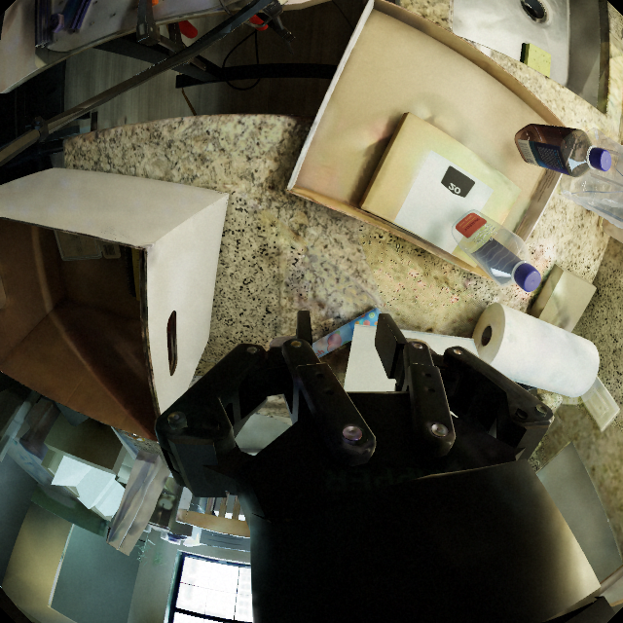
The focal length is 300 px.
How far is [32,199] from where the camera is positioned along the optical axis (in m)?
0.23

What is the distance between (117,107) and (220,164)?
1.19 m

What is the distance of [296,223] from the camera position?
45.4 cm

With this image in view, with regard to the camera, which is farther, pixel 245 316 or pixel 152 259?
pixel 245 316

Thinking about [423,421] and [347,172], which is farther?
[347,172]

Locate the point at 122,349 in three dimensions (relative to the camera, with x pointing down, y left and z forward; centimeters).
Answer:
(7.3, 36.1, 48.3)

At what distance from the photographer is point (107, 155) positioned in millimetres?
374

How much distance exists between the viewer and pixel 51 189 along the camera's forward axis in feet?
0.90

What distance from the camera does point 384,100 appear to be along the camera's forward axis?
340 millimetres

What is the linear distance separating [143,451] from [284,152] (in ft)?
2.67

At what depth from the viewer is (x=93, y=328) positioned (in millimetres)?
496

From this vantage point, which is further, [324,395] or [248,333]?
[248,333]

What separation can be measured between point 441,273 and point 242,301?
1.202ft

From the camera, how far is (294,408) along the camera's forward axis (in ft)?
0.35

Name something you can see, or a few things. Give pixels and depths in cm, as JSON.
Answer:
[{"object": "white paper towel roll", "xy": [521, 348], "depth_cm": 42.2}, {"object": "bottle", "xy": [555, 155], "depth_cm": 26.9}, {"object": "yellowish-beige box", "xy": [415, 173], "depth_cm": 37.9}]

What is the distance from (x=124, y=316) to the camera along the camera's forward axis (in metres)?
0.55

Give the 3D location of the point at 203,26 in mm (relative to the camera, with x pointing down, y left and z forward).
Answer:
(-1198, 452, 773)

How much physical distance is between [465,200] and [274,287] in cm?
35.3
